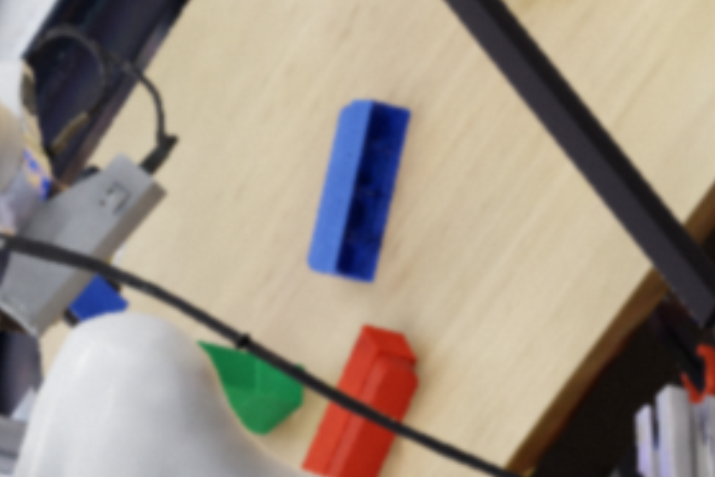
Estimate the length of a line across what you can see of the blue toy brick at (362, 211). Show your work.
True span: about 12.8 cm
Edges: (348, 279), (386, 104)
Span in pixels = sqrt((386 - 348)^2 + (279 - 104)^2) = 179 px
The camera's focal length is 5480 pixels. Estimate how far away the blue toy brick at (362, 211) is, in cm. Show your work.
Distance = focal length * true span / span in pixels = 5480 * 12.8 / 179 = 391.9 cm
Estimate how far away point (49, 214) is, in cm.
371.3
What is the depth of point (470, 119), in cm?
381.8
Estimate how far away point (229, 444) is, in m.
3.338
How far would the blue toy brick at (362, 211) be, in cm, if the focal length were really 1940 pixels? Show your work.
Distance = focal length * true span / span in pixels = 1940 * 12.8 / 179 = 138.7 cm
